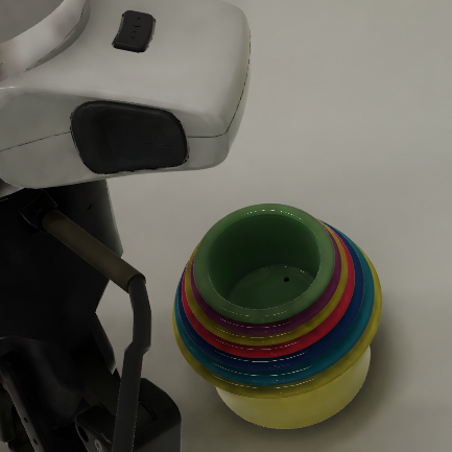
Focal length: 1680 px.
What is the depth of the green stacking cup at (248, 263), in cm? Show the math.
True span ≈ 5.5 cm
Edge pixels: (193, 263), (335, 263)
Span in pixels = 335 − 193 = 142 px
Distance = focal length × true span / span in pixels = 1680 × 5.5 / 142 = 65.1 cm
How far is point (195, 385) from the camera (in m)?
0.713
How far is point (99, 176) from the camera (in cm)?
48.0
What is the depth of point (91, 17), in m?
0.488
